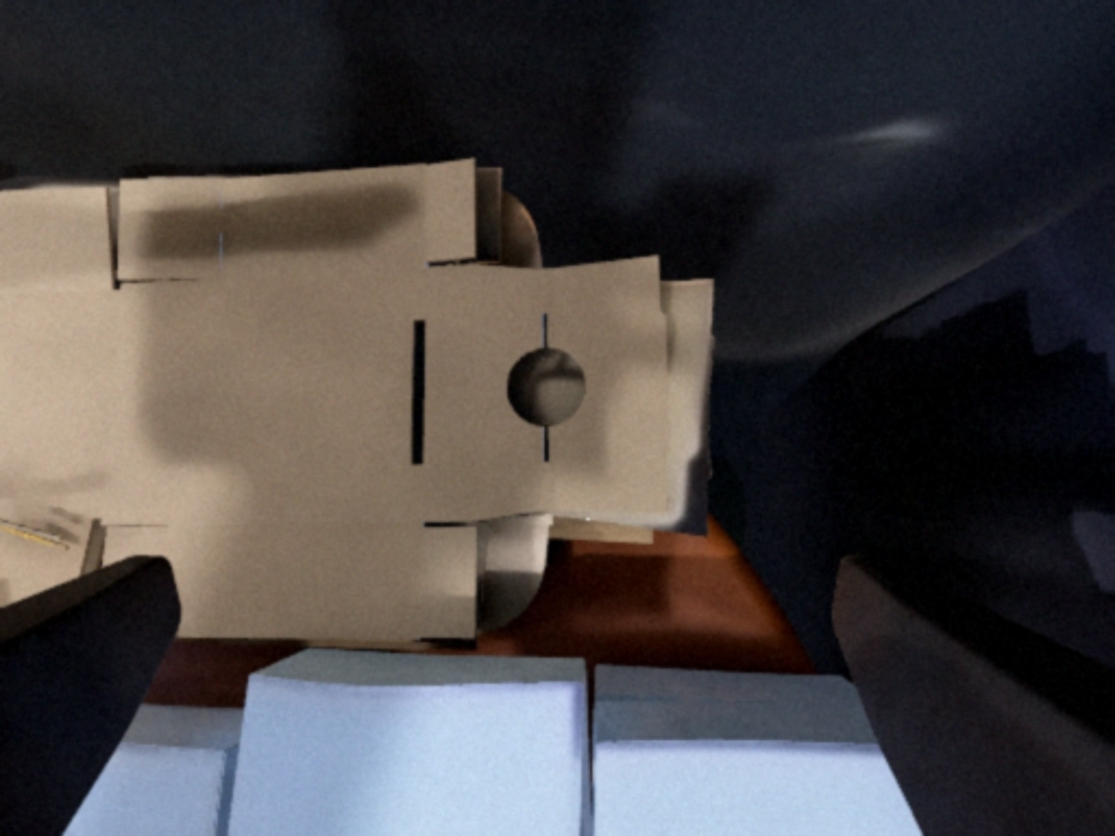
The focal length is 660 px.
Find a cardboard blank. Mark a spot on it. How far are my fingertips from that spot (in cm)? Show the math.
Where the fingertips would meet: at (506, 592), depth ≈ 8.7 cm
Cardboard blank: at (305, 486), depth ≈ 18.3 cm
Ahead = object depth − fingertip depth = 18.3 − 8.7 = 9.6 cm
Right of the fingertips ≈ -6.3 cm
Down from the fingertips ≈ -0.4 cm
Total distance = √(ahead² + right² + down²) = √(9.6² + (-6.3)² + (-0.4)²) = 11.5 cm
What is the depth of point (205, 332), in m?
0.193
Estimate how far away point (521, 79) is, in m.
0.217
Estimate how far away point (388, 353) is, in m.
0.186
